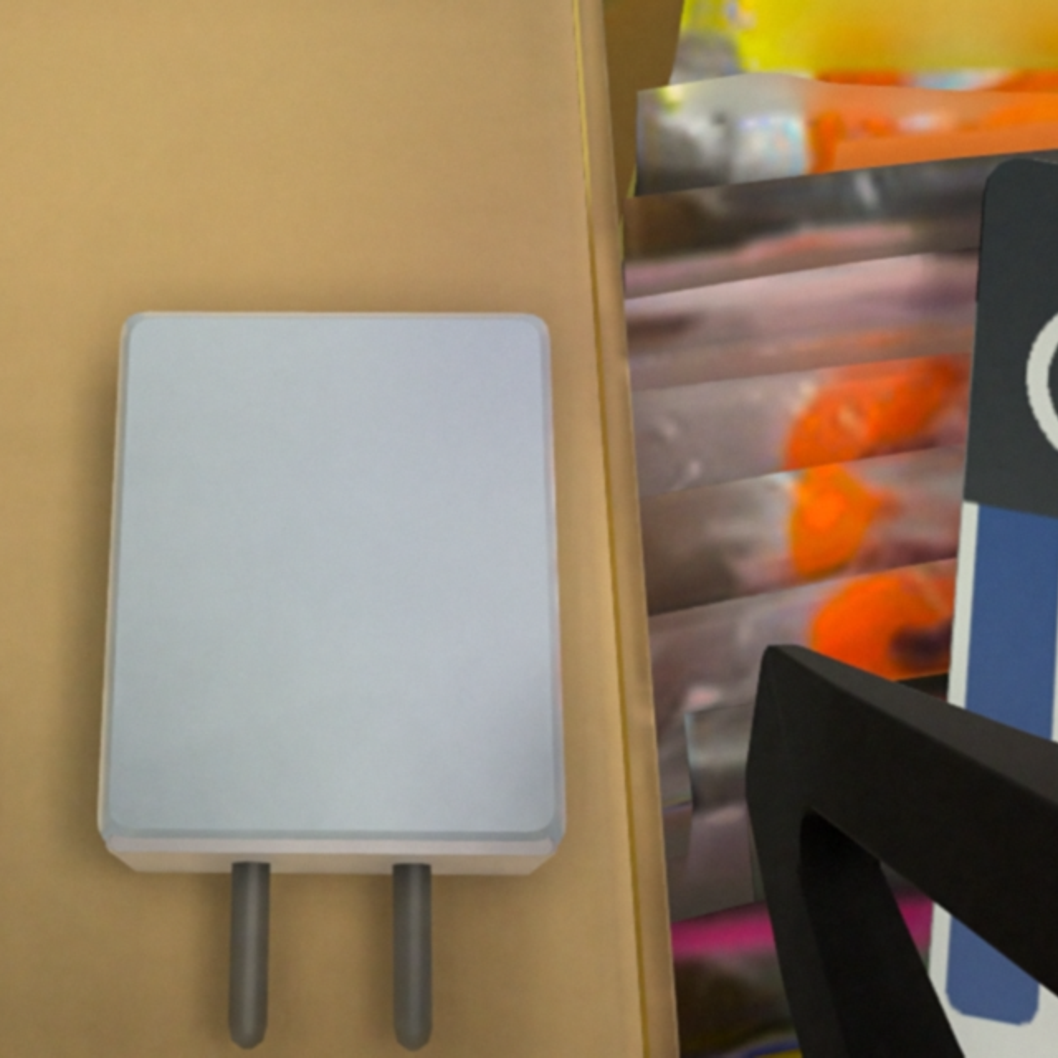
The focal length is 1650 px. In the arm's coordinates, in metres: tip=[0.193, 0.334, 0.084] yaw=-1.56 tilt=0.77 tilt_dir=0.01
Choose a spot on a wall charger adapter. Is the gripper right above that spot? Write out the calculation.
Wall charger adapter: pixel (268, 531)
Spot straight below the gripper: (343, 767)
Offset right in the picture ≈ -0.008 m
Offset up in the picture ≈ 0.024 m
Picture right, in the arm's axes = (cos(yaw), sin(yaw)) = (cos(-1.56), sin(-1.56)) = (0.011, -1.000)
Picture up, in the arm's axes = (-sin(yaw), cos(yaw)) = (1.000, 0.011)
Move = offset right × picture right + offset up × picture up = -0.008 × (0.011, -1.000) + 0.024 × (1.000, 0.011) = (0.024, 0.008) m
Goal = tip + move = (0.193, 0.334) + (0.024, 0.008) = (0.217, 0.342) m
Length of the move = √(0.024² + 0.008²) = 0.025 m
Lined up (within 0.02 m)? 0.025 ≥ 0.02, so no
